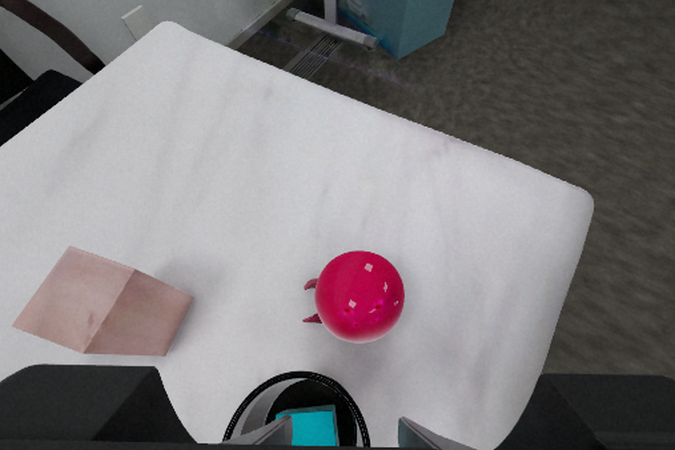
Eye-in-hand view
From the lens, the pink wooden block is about 219 millimeters away.
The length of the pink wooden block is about 113 millimeters.
